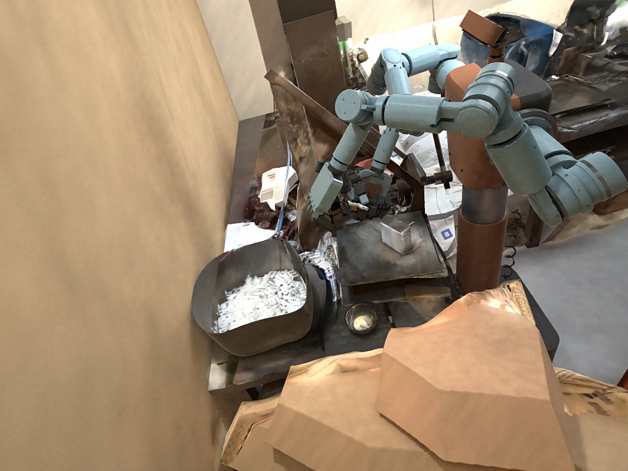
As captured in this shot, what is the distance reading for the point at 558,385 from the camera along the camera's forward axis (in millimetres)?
793

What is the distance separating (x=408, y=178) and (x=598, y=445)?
849 millimetres

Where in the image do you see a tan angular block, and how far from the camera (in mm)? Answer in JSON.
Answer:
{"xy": [503, 411], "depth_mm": 730}

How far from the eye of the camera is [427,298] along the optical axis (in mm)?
1265

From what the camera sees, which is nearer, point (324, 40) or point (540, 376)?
point (540, 376)

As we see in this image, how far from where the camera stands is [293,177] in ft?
5.395

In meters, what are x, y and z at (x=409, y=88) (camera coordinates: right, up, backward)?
(0.278, 0.431, -1.166)

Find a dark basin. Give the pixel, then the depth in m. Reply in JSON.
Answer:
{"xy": [272, 259], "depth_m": 1.417}

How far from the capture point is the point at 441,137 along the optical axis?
2337mm

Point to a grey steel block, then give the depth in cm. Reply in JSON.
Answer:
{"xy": [401, 234], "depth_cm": 123.9}

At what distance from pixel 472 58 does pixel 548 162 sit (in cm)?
168.5

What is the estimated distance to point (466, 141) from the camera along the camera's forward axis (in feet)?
3.611

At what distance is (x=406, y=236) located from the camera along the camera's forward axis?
126.1 centimetres

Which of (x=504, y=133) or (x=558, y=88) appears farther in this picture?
(x=558, y=88)

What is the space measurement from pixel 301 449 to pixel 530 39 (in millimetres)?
2162

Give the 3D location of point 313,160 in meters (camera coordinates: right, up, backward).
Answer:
(-0.003, 0.243, -1.280)

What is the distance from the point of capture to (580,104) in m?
1.805

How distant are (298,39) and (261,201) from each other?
2.481 feet

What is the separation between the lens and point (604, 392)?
904mm

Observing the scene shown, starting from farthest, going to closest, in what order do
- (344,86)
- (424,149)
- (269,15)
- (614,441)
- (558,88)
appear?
(424,149) → (558,88) → (344,86) → (269,15) → (614,441)
